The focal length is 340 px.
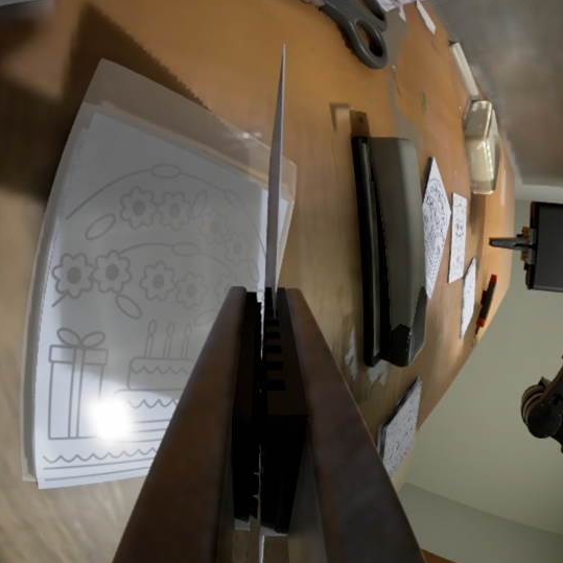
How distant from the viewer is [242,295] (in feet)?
0.204

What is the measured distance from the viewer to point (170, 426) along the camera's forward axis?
0.092 feet

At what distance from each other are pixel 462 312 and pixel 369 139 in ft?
1.428

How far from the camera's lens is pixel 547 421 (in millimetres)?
458

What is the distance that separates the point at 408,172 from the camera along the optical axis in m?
0.191

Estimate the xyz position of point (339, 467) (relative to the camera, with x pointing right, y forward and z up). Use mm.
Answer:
(5, 25, -15)

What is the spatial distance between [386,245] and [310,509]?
0.205 m

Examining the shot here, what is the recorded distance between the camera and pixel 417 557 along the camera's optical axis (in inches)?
0.63

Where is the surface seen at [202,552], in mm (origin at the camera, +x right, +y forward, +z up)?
(-5, 16, -17)

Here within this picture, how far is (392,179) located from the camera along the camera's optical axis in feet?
0.644

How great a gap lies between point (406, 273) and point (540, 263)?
1.330 feet

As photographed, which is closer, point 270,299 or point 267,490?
point 267,490

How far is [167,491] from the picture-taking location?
2.1 centimetres

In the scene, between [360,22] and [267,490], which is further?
[360,22]

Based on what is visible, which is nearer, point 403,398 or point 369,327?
point 369,327

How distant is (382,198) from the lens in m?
0.205
